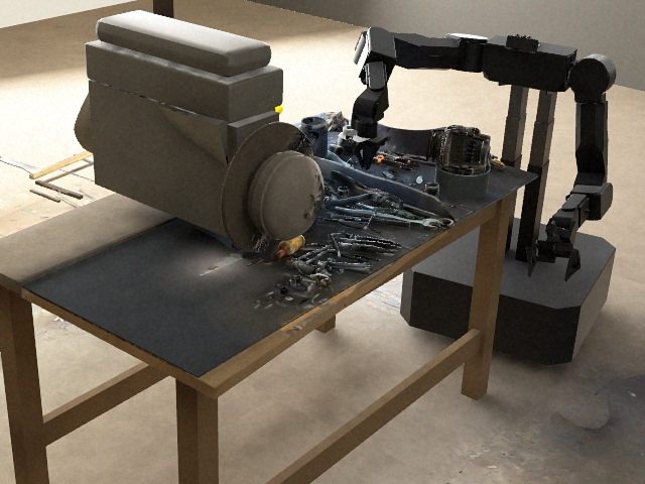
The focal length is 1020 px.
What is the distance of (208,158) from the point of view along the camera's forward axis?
7.455ft

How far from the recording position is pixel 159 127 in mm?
2340

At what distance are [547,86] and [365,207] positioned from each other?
0.82 m

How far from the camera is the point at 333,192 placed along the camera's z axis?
272.3cm

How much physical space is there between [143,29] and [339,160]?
768 millimetres

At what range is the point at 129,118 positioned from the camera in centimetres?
239.7

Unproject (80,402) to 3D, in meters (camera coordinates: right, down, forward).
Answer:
(-0.630, 0.418, 2.657)

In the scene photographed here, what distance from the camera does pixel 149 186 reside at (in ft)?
7.98

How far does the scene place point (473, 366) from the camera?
3.12 metres

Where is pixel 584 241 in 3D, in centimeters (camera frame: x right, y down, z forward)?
(93.2, -0.2, 364.3)

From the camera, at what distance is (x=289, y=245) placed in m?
2.38

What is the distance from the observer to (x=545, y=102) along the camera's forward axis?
3236 mm

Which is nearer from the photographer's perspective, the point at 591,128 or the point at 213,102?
the point at 213,102

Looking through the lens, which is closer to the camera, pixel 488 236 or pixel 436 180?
pixel 436 180

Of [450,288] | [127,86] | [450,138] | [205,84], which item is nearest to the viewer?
[205,84]

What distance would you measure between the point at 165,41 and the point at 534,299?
1544 mm

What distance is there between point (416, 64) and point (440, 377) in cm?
94.1
